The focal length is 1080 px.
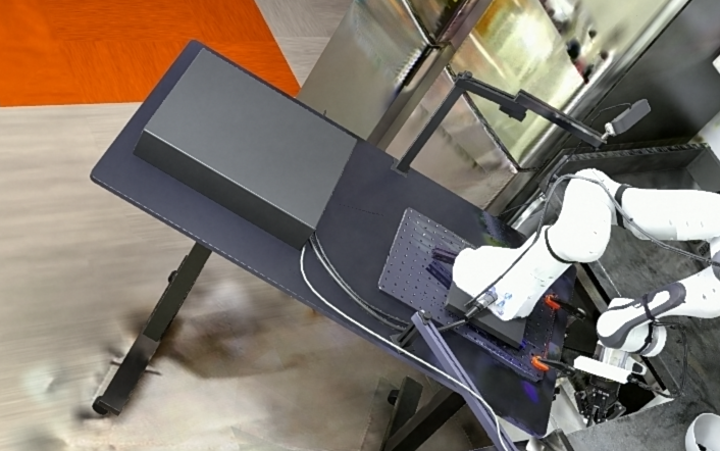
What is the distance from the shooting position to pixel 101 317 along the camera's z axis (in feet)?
10.426

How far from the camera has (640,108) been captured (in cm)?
263.0

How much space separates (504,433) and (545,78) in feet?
3.452

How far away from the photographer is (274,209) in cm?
244.3

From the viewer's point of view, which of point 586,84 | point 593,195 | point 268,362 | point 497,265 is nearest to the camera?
point 593,195

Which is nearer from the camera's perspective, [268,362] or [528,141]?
[528,141]

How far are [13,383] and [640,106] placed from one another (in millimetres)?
1804

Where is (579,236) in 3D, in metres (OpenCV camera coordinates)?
(0.473, 0.023, 2.336)

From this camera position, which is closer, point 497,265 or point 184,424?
point 497,265

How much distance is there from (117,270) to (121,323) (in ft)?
0.628

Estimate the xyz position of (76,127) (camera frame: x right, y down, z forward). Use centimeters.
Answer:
(-95.2, -33.1, 358.2)

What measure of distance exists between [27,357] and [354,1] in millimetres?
1547

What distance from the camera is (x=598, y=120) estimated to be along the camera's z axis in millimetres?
2999

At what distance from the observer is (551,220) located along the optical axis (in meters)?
3.273

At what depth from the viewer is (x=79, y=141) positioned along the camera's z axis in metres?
3.548

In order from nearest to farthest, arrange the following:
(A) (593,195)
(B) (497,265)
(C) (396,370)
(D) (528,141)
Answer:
(A) (593,195), (B) (497,265), (D) (528,141), (C) (396,370)

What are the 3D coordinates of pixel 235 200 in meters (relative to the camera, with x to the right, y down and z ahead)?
(-0.287, -0.057, 2.459)

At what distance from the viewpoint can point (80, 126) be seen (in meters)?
3.591

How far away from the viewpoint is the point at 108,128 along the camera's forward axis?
11.954ft

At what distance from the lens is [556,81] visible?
288.9 centimetres

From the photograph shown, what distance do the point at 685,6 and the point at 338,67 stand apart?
1319mm

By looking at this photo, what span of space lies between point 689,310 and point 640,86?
2.345ft

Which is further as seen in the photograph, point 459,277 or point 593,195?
point 459,277
